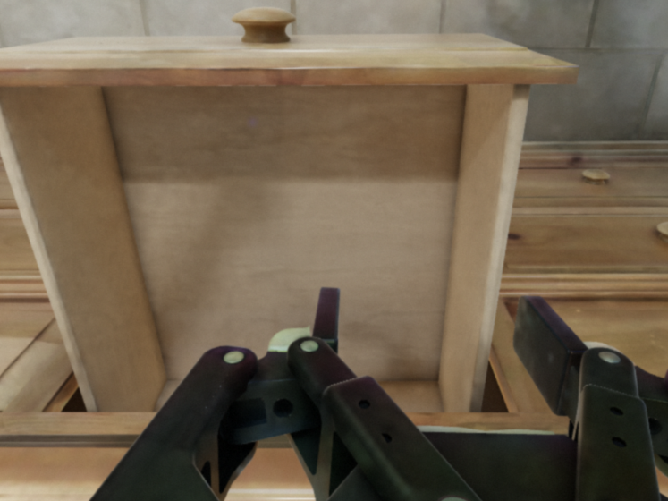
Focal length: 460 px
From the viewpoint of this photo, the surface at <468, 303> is 40.5 cm away.
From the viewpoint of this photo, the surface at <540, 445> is 9.3 cm away.
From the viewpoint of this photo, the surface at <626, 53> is 92.9 cm away.
